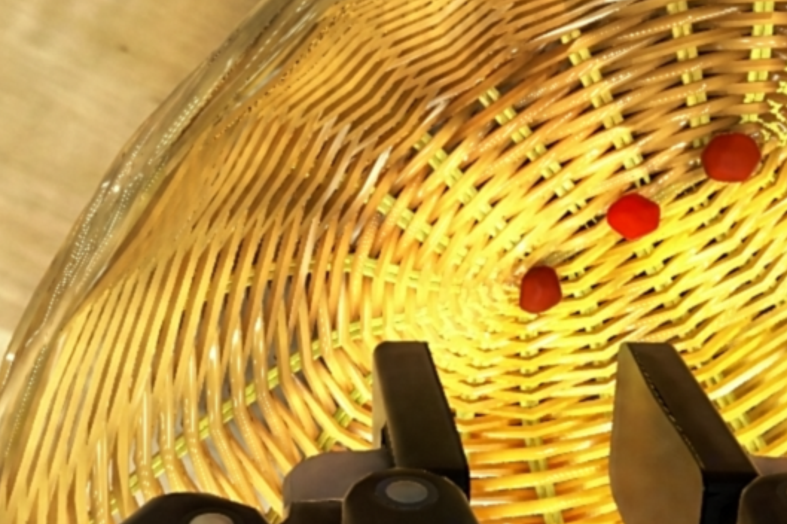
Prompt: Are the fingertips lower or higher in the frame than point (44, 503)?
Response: higher

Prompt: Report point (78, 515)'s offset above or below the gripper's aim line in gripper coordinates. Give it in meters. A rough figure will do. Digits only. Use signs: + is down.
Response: 0.03

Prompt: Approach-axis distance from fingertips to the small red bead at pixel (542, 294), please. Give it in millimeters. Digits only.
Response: 63

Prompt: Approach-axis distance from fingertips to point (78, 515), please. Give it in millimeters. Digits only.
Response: 22

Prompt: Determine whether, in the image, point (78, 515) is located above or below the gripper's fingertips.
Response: below

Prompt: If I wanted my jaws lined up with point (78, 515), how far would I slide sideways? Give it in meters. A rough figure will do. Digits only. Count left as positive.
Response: 0.06

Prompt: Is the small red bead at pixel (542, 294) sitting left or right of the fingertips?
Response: right

